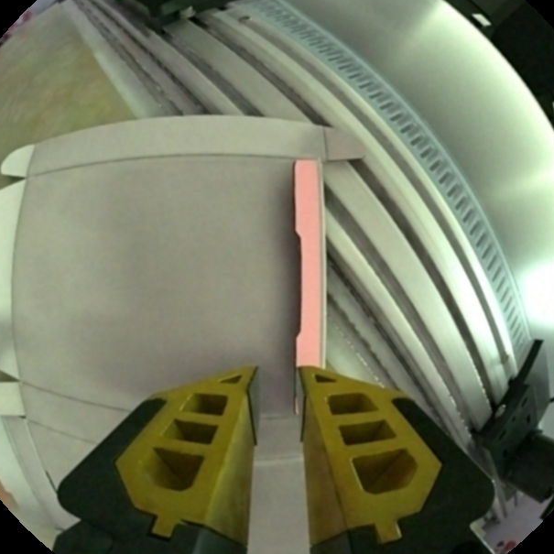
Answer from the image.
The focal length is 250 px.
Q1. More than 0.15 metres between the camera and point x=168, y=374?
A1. No.

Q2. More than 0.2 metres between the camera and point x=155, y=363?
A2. No.

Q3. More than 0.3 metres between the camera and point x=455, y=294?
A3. No.

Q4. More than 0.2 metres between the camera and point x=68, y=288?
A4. No.

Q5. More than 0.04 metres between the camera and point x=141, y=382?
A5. Yes.

